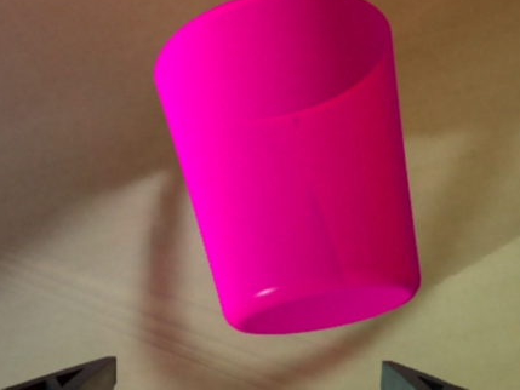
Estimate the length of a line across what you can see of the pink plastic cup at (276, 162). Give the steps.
Physical size ≈ 6.2 cm
Edges: (183, 174), (403, 146)
Size in the image = √((403 − 183)² + (174 − 146)²) = 222 px
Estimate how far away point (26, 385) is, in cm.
9.5
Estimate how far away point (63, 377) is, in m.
0.102
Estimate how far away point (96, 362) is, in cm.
11.0
